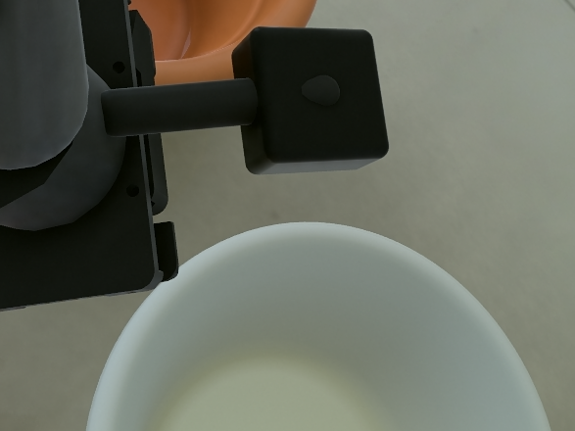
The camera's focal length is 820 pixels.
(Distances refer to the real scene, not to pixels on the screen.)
A straight line from pixel column 102, row 253 to pixel column 13, row 111 would be 0.075 meters long.
The distance separating pixel column 315, row 42 and pixel column 119, row 75 is roughly 0.064 meters.
The depth at pixel column 20, row 246 is 0.259 meters.
From the viewpoint of this photo, pixel column 102, row 253 is 0.257 meters away.
Comparing how far pixel column 3, row 7 and pixel column 315, row 42 are from the camera, the nearer is pixel column 3, row 7.
The distance from pixel column 113, row 264 to pixel column 20, row 246 is 0.030 meters.
